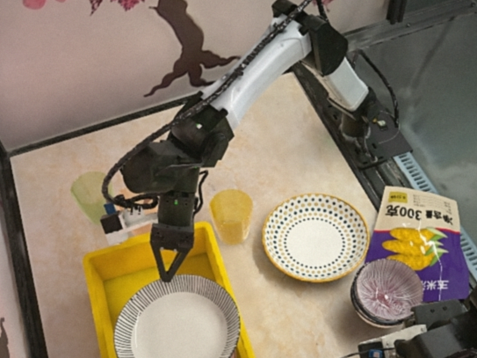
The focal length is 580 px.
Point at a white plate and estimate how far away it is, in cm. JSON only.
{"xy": [197, 343], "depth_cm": 91.6}
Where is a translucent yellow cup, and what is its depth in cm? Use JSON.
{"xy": [227, 208], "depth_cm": 115.8}
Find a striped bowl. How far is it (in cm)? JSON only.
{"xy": [380, 295], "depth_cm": 102.9}
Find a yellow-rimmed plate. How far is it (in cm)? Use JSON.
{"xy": [332, 230], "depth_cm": 114.6}
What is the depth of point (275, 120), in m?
1.318
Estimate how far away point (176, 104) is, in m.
1.446
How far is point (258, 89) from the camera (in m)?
0.872
